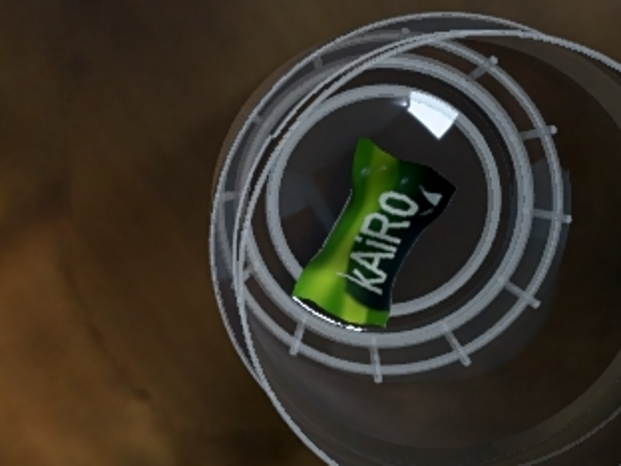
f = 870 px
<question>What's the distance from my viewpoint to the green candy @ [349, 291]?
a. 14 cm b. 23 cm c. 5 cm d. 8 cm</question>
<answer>b</answer>
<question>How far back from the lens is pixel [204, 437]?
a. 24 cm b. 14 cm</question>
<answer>a</answer>
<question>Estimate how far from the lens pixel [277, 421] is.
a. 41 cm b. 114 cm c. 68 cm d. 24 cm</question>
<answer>d</answer>
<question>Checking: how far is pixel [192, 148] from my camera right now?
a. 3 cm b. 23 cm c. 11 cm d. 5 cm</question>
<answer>b</answer>
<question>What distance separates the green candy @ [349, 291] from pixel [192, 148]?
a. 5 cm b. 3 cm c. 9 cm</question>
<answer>a</answer>
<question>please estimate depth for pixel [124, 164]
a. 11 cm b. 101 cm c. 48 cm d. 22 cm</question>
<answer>d</answer>
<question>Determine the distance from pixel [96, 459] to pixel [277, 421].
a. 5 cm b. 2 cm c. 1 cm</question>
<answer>a</answer>
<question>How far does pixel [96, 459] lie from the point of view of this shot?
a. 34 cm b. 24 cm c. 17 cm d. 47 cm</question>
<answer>b</answer>
